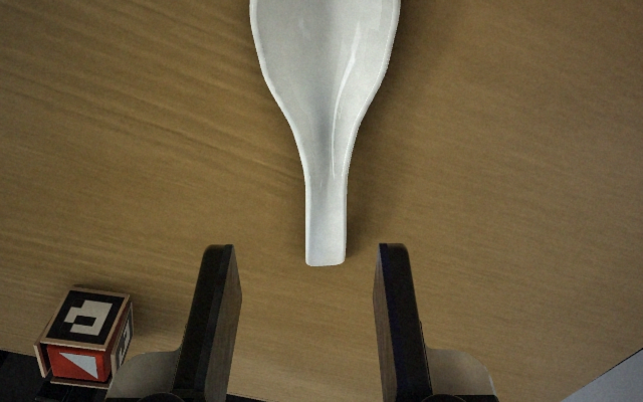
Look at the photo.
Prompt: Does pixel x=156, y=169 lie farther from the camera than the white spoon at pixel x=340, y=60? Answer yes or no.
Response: yes

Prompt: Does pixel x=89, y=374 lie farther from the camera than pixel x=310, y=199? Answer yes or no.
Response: yes

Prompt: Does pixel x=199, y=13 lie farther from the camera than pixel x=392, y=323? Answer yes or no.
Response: yes

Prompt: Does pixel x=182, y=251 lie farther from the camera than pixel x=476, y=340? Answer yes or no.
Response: no

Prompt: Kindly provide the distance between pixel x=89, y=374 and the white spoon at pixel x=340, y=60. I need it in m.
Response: about 0.183 meters

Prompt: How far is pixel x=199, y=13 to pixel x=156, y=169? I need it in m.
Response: about 0.063 meters

